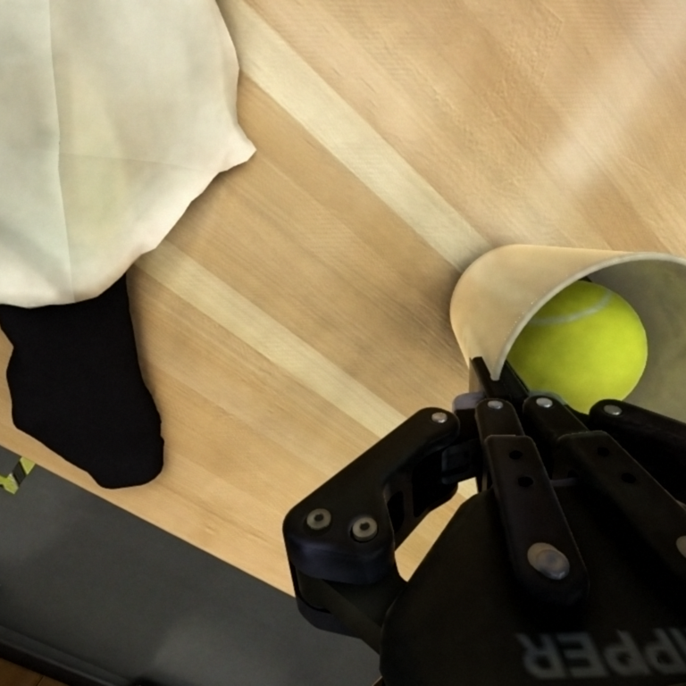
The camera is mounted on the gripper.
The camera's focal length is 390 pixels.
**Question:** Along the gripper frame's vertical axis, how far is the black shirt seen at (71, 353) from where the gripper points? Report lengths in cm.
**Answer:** Down 1.3 centimeters.

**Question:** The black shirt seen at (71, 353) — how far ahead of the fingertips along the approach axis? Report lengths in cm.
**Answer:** Around 5.7 centimeters.

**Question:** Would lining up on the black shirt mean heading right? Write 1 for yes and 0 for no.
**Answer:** 0

